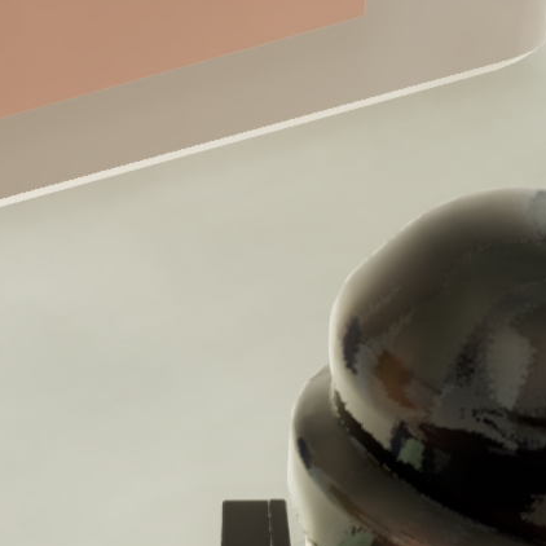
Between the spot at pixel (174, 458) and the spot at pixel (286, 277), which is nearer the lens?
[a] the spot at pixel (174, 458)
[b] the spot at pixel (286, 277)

a

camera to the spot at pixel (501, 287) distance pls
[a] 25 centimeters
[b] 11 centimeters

b

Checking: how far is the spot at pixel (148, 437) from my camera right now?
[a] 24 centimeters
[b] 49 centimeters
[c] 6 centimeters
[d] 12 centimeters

a

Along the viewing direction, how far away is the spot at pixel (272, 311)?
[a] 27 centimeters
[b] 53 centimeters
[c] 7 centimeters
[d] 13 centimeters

a

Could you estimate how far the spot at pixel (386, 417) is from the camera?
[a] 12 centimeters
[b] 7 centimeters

a

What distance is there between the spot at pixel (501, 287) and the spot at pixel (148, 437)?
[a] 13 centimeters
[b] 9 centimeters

a

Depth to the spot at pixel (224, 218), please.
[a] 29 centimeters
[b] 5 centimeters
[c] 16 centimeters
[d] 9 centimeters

a

